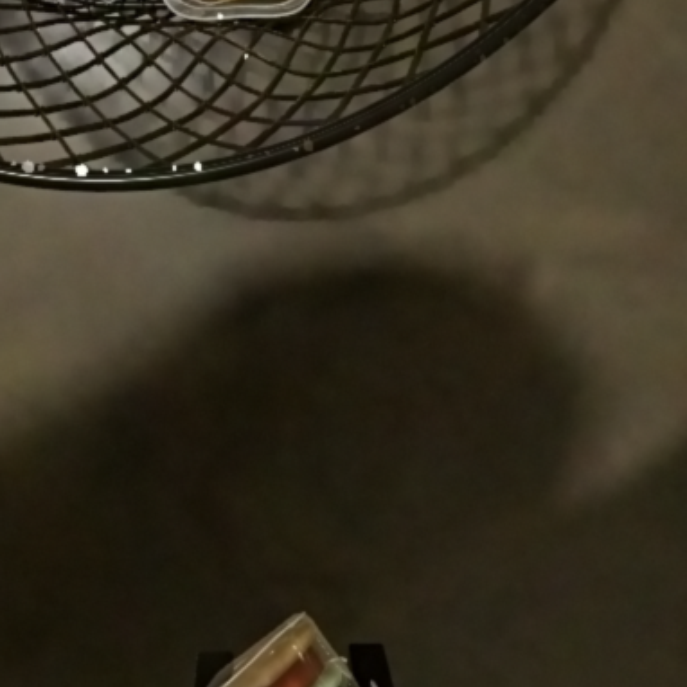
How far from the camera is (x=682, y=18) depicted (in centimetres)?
20.4

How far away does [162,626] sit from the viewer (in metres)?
0.25

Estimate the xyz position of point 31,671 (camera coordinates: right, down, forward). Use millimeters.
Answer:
(-111, 117, 249)

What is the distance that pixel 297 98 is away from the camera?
119 millimetres

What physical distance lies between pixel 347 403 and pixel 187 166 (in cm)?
14.3

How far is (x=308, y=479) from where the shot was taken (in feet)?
0.77

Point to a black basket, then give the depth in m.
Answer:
(223, 166), 0.094 m

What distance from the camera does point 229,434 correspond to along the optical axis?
0.749ft

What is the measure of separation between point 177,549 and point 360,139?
0.14 meters

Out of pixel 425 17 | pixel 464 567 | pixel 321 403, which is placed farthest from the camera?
pixel 464 567

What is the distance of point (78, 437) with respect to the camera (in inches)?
8.80

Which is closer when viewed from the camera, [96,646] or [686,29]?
[686,29]

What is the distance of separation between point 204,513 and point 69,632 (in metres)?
0.07

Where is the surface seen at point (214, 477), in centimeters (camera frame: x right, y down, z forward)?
(-4.2, 4.4, 23.2)

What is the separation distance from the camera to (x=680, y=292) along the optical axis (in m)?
0.23

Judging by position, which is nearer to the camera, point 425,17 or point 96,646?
point 425,17

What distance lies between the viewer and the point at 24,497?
0.23 m

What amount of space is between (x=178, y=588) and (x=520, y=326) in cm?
14.3
